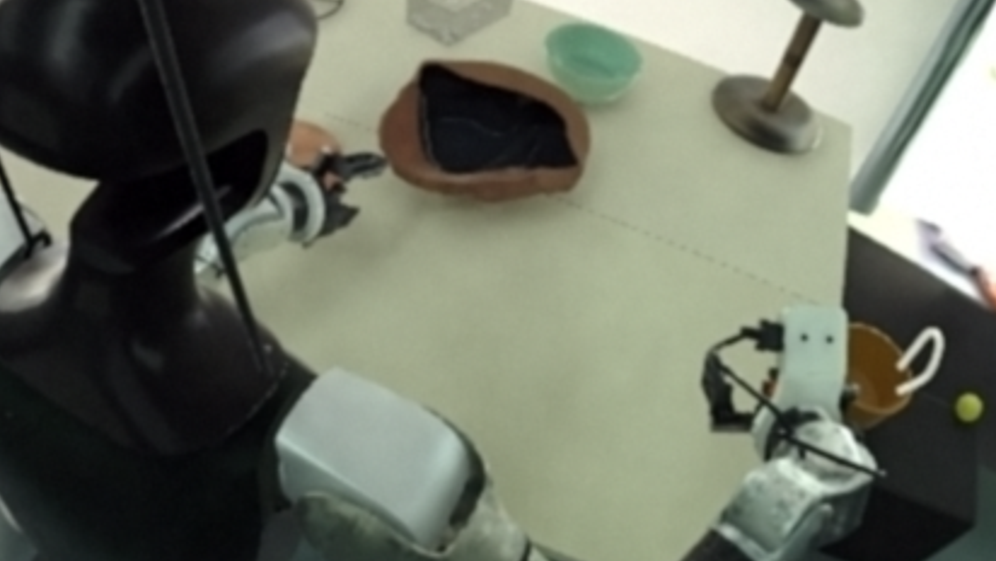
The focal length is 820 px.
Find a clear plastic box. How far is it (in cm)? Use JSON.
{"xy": [426, 3], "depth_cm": 105.2}
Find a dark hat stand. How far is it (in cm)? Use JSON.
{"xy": [762, 117], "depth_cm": 106.2}
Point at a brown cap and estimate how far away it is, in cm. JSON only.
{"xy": [467, 151], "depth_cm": 94.1}
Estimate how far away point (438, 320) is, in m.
0.800
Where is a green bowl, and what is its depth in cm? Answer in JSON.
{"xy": [595, 68], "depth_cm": 108.2}
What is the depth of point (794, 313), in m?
0.529
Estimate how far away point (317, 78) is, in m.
1.007
